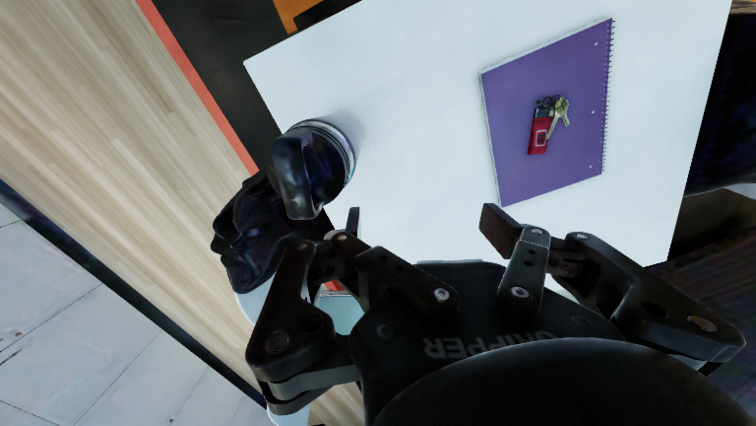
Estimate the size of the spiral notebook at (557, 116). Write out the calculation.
Actual size ≈ 27.0 cm
Endpoints: (545, 41), (568, 185)
Size in the image = sqrt((568 - 545)^2 + (185 - 41)^2) = 146 px
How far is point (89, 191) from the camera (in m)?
1.218
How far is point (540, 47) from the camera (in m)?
0.355
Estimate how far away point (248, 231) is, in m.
0.437
